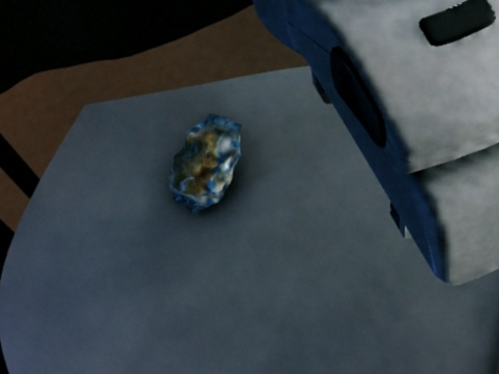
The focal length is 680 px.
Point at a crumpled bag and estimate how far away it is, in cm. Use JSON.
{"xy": [214, 156], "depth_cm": 47.6}
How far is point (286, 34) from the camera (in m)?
0.232
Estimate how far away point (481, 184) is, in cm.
21.3
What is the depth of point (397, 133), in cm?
18.9
